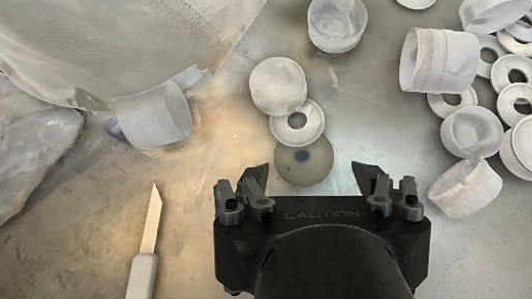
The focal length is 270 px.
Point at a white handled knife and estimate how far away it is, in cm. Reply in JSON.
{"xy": [141, 289], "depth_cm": 21.2}
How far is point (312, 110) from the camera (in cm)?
26.6
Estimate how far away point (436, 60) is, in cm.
22.7
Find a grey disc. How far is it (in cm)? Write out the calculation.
Position in the image: (320, 153)
Edges: (275, 167), (333, 157)
Size in the image = sqrt((333 - 275)**2 + (167 - 157)**2) = 59 px
Actual size ~ 5.5 cm
Depth = focal length * actual size / size in the image = 270 * 5.5 / 59 = 25.2 cm
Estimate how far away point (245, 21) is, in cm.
24.5
